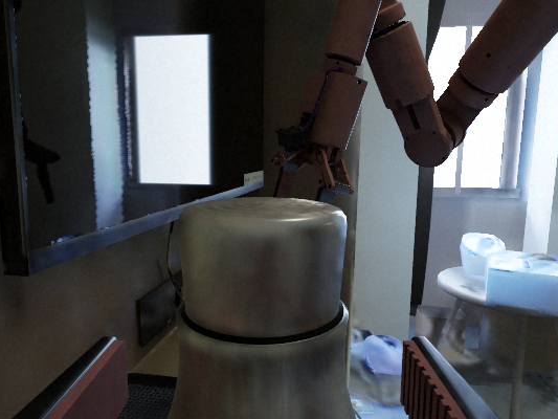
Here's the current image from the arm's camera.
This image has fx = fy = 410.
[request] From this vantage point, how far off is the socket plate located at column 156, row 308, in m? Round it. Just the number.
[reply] 0.82
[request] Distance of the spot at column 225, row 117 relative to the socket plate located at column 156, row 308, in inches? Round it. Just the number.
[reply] 17
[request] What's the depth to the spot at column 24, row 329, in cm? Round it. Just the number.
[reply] 50
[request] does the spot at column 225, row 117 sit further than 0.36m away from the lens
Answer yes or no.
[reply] Yes
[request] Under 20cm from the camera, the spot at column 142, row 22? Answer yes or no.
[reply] No
